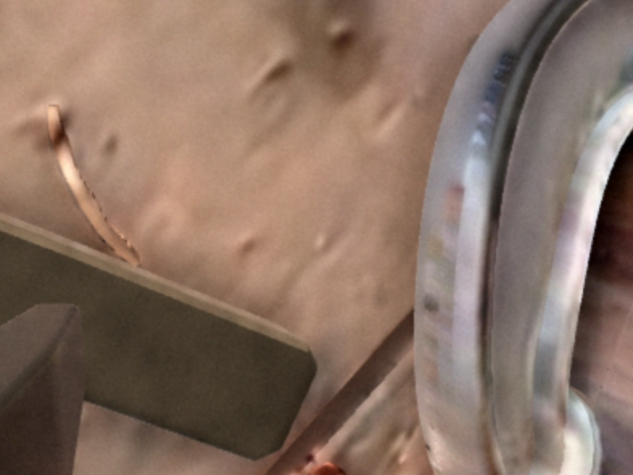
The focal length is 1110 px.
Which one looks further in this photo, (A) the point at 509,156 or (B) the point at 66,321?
(A) the point at 509,156

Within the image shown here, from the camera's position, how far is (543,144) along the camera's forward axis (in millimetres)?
266

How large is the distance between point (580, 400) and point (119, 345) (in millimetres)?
111

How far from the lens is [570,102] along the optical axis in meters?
0.271

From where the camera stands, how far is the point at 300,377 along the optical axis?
0.250 m

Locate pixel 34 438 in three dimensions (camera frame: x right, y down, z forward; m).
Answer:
(-0.023, 0.017, 0.091)

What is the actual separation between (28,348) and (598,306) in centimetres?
20.4

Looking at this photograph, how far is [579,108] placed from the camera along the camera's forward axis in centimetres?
27.2

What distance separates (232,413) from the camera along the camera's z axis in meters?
0.243

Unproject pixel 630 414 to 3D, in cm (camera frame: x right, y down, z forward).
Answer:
(7.2, 4.0, 26.0)

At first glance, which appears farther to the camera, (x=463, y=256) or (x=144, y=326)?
(x=463, y=256)

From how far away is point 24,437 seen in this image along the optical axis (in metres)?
0.089

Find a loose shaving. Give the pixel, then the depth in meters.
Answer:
(94, 211), 0.239 meters

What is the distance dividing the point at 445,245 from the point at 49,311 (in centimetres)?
16.1

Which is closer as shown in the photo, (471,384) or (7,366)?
(7,366)

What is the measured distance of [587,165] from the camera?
0.887ft

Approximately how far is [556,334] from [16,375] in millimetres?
194

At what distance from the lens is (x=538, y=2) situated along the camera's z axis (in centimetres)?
26.4
